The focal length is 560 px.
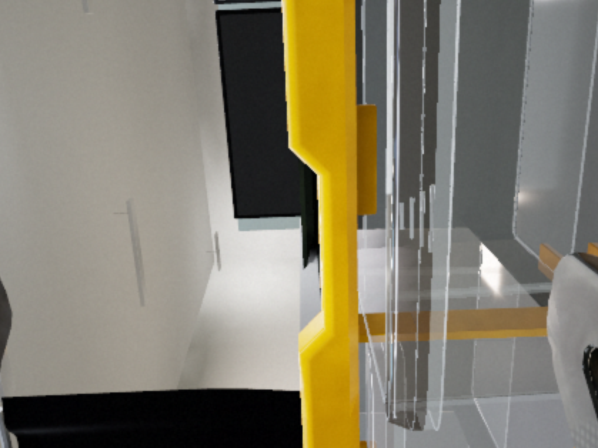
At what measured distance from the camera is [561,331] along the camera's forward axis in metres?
0.09

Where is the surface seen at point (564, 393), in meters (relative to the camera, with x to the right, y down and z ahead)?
(0.042, 0.027, 0.089)

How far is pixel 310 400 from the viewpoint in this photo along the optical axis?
0.18m

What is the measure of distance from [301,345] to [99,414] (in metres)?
1.44

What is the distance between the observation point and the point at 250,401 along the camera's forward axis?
144.4cm

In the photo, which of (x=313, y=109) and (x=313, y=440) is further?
(x=313, y=440)

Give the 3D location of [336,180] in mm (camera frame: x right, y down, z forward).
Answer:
(11, -13, 161)

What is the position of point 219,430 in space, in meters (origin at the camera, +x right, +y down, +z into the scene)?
(-0.213, 0.549, 1.490)

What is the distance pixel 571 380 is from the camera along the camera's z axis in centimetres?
8.7

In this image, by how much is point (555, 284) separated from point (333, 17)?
0.298ft

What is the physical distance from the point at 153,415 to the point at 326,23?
1.47 metres

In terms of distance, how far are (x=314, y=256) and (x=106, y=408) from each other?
54.52 inches

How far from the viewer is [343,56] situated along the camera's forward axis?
0.15 m

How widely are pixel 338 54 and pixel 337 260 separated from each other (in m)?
0.06

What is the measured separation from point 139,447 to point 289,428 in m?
0.41

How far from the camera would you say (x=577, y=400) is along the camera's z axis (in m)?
0.09

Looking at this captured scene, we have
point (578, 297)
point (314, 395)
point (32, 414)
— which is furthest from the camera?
point (32, 414)

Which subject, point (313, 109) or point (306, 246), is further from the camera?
point (306, 246)

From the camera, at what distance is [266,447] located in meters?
1.49

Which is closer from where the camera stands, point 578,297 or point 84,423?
point 578,297

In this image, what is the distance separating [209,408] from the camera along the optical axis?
1453 mm

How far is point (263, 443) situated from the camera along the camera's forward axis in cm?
149.2

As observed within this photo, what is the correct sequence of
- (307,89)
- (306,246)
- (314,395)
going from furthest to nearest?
(306,246), (314,395), (307,89)
